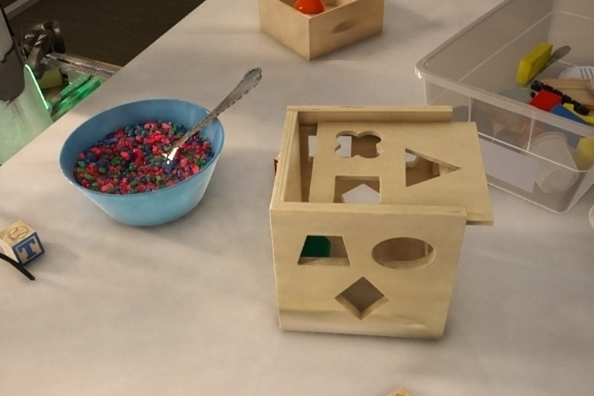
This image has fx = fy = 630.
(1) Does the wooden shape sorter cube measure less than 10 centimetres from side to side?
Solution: no
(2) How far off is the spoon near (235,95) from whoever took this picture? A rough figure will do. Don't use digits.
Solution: sixty-nine centimetres
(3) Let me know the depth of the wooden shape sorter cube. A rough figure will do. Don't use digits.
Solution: forty-nine centimetres
